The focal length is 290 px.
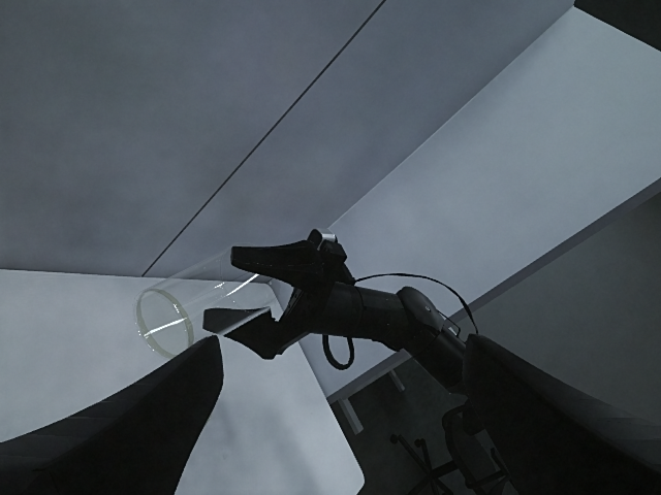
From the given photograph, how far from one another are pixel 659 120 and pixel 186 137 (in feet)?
2.843

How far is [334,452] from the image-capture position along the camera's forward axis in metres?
0.694

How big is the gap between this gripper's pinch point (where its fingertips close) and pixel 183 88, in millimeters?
411

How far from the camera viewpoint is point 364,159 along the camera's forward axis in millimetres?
697

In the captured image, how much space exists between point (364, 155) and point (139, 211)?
47.7cm

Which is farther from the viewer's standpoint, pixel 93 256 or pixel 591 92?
pixel 591 92

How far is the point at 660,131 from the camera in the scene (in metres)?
0.554

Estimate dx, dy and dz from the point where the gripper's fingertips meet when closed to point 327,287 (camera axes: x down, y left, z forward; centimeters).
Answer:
(-0.8, 0.7, 14.3)

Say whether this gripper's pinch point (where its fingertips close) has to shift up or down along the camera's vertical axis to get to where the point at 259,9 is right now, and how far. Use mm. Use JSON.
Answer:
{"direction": "up", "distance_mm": 334}

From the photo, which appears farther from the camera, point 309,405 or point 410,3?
point 309,405

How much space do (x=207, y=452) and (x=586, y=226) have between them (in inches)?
33.14

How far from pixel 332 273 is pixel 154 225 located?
426 mm

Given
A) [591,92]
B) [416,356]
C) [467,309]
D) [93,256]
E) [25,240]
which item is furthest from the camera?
[591,92]

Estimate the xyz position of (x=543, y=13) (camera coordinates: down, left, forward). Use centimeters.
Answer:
(-50.4, -45.9, 61.8)

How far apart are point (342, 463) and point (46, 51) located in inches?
34.67

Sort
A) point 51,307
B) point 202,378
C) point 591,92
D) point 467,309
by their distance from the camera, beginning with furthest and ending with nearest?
point 591,92 > point 51,307 > point 467,309 > point 202,378

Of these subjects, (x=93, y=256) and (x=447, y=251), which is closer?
(x=93, y=256)

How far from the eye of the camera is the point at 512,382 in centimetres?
8.3

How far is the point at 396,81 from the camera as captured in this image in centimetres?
55.2

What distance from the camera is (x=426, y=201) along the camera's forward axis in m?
0.756

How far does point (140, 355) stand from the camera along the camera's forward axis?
1.687 feet

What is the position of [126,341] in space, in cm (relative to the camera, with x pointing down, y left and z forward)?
(16.8, 36.3, 51.1)

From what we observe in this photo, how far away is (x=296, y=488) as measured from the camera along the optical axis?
56.6 cm

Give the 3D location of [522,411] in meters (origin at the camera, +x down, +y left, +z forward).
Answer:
(0.046, -0.053, 0.080)

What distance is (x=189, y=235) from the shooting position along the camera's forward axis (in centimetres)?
59.4

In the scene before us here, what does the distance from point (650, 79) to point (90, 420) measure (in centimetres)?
93.3

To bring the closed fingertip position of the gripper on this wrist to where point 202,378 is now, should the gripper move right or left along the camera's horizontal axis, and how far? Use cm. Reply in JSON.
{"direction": "left", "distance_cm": 5.0}
